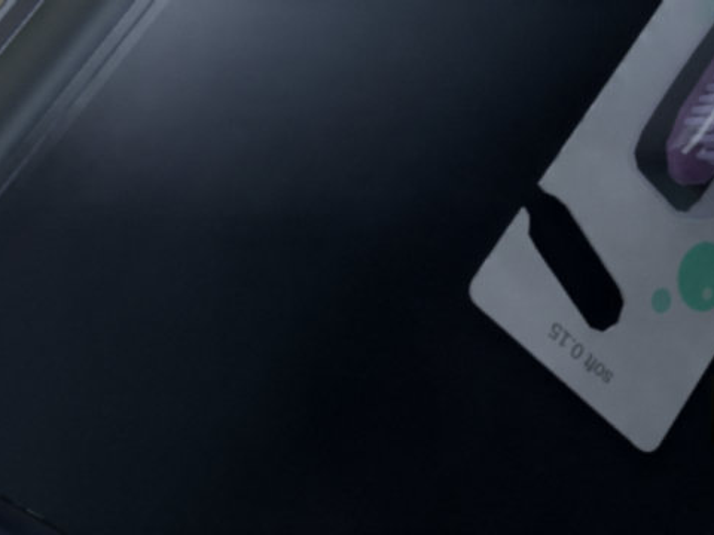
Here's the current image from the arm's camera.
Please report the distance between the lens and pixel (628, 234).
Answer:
Roughly 175 millimeters from the viewpoint.
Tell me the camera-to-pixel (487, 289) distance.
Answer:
Close to 163 millimeters.
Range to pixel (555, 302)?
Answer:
I'd estimate 170 millimeters.
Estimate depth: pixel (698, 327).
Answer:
Maybe 184 millimeters.
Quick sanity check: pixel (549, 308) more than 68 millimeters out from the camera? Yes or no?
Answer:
yes
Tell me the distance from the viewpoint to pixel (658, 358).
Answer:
Pixel (658, 358) sits about 181 millimeters away.
